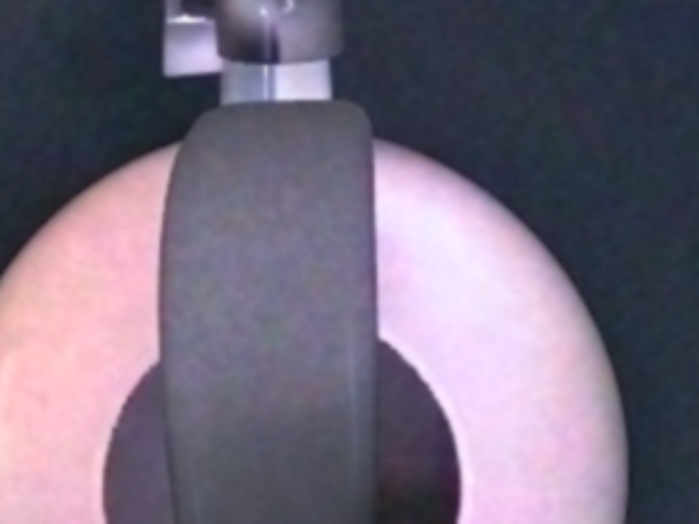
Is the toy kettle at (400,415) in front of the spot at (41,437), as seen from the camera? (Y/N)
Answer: N
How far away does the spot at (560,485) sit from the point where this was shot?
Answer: 23.0 cm
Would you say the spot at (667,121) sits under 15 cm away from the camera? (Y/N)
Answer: N
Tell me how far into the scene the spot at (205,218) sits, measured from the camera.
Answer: 16.6 cm
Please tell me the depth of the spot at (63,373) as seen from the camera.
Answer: 22.4 cm
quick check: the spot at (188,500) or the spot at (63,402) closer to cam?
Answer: the spot at (188,500)
